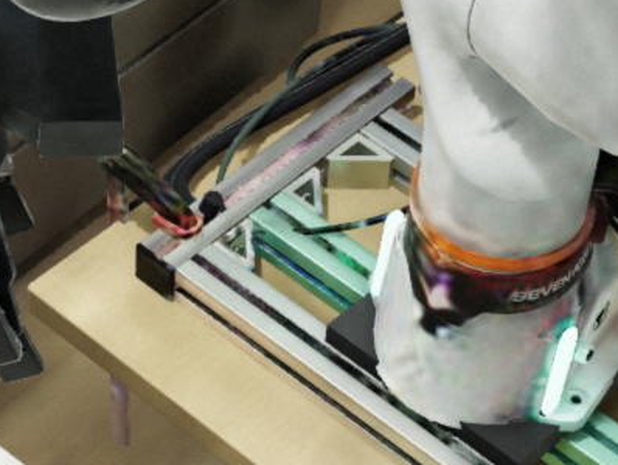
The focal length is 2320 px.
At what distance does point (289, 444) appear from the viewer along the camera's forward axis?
63.40 inches

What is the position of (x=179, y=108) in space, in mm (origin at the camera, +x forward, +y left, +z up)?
(2781, 156, 149)

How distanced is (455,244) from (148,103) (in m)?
1.276

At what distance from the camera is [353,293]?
167.0cm

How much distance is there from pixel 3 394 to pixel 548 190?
48.92 inches

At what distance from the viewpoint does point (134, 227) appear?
1741mm

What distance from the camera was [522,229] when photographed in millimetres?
1453

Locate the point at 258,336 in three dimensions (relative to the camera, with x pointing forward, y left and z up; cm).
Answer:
(164.0, 3.6, -7.4)

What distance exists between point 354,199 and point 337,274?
0.116 m

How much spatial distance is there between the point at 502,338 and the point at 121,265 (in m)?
0.329

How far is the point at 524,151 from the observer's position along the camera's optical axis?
1427 mm

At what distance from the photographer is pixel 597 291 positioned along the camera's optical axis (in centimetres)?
156.1

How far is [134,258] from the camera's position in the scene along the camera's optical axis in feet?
5.639

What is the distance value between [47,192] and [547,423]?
1.158 m

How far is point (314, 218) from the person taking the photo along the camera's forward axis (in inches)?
67.46

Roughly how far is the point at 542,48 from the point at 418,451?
1.211 ft

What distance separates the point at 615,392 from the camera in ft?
5.457

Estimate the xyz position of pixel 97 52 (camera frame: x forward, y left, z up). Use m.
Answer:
(1.001, 0.092, 0.078)
